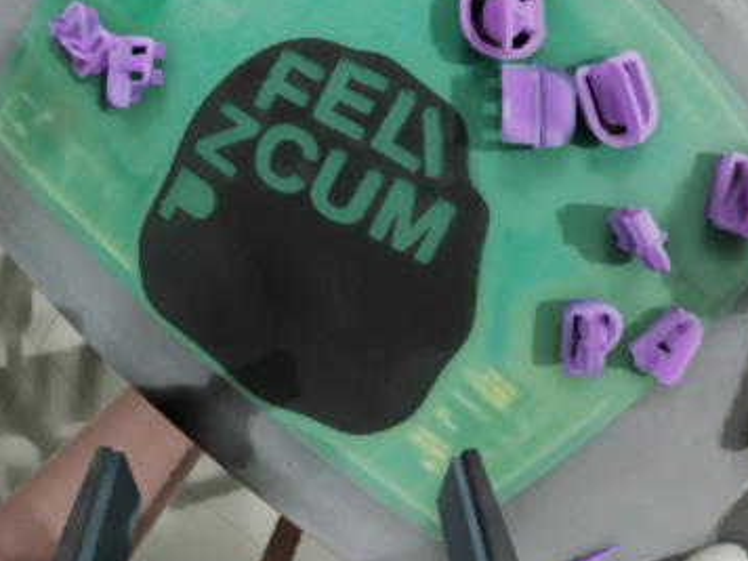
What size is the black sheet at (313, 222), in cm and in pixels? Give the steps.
Actual size ≈ 12.3 cm
Edge pixels: (174, 159), (476, 297)
Size in pixels = sqrt((476 - 174)^2 + (297 - 159)^2) = 332 px
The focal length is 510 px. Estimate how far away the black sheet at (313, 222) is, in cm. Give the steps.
Distance from the camera = focal length * actual size / size in pixels = 510 * 12.3 / 332 = 18.9 cm
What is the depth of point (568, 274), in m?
0.164
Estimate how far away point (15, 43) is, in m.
0.199
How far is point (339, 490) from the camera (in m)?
0.217
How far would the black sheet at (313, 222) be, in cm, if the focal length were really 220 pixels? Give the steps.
Distance from the camera = focal length * actual size / size in pixels = 220 * 12.3 / 332 = 8.2 cm
